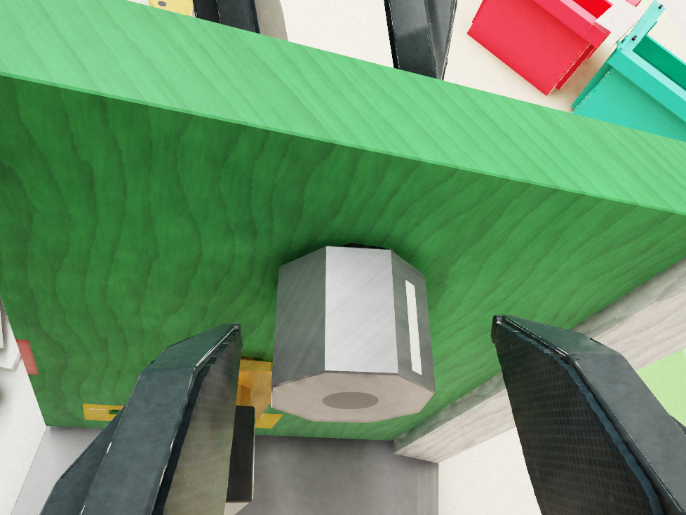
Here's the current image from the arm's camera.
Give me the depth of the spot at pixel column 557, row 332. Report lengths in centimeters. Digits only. 9.1
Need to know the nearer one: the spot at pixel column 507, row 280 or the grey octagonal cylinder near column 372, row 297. grey octagonal cylinder near column 372, row 297
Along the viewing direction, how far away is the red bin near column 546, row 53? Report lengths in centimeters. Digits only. 48.4
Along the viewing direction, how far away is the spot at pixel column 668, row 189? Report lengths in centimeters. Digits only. 10.2
